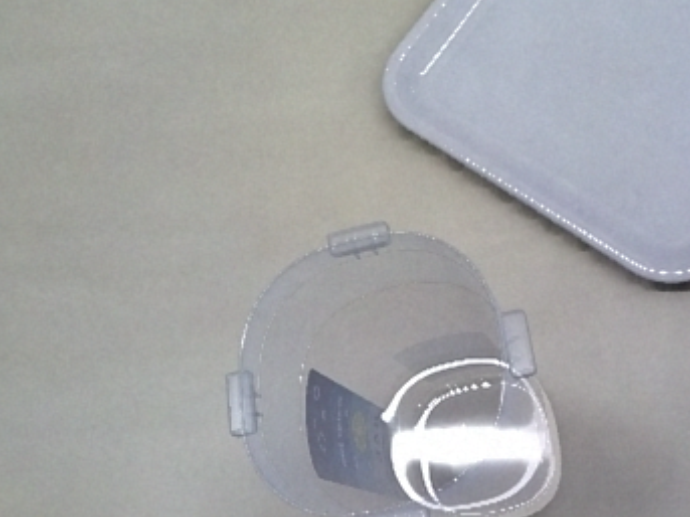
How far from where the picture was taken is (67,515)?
0.471 metres

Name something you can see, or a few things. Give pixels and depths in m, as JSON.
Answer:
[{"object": "rectangular tray", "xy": [626, 21], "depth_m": 0.453}, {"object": "clear plastic jug", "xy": [389, 320], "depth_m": 0.343}]

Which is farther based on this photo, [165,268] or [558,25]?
[165,268]

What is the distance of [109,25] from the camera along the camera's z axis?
1.841 feet

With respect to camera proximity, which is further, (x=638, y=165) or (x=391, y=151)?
(x=391, y=151)

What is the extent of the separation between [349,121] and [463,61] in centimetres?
6.6

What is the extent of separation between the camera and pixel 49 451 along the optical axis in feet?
1.591

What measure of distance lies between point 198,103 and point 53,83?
9.4 centimetres

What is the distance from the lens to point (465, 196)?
455 mm

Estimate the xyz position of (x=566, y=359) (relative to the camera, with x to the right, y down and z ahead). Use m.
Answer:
(0.098, 0.044, 0.414)

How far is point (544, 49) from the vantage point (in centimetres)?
46.3

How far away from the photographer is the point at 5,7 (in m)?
0.592

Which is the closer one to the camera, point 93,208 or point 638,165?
point 638,165

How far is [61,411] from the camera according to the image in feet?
1.608

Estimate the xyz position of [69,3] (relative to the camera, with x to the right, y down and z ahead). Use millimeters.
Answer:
(-159, -149, 577)

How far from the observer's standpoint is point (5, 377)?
507 mm

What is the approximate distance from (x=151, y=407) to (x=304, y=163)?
140mm

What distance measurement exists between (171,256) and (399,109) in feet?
0.453
